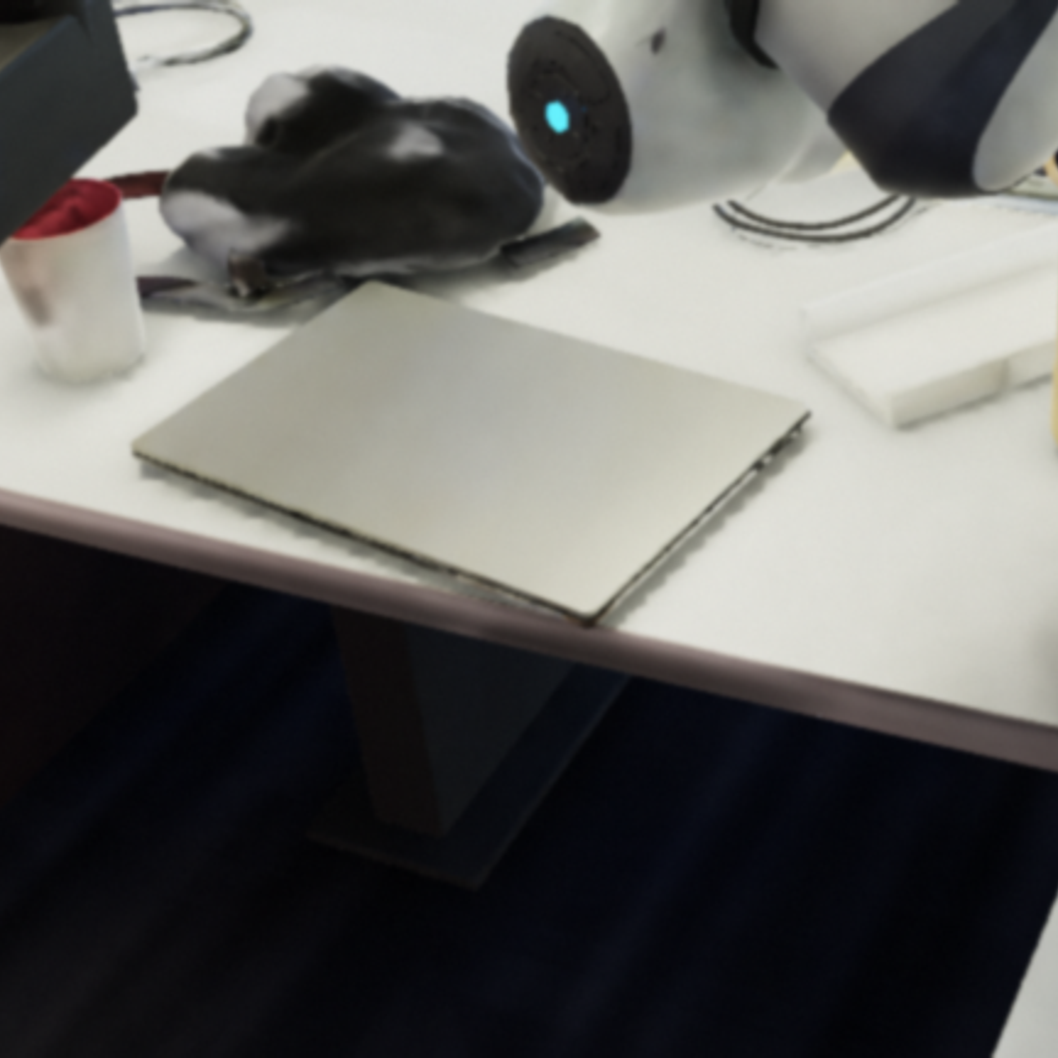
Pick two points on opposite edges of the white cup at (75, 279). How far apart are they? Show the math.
True span ≈ 7.8 cm
Endpoints: (10, 290), (134, 270)
Apparent span = sqrt((134 - 10)^2 + (290 - 270)^2) = 126 px
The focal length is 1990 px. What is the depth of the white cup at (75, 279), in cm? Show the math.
Depth = focal length * true span / apparent span = 1990 * 7.8 / 126 = 123.2 cm
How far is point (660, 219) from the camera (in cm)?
141.4
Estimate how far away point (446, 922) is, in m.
1.90
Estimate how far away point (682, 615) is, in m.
1.04
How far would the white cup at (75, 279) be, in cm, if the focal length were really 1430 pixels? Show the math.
Depth = focal length * true span / apparent span = 1430 * 7.8 / 126 = 88.5 cm
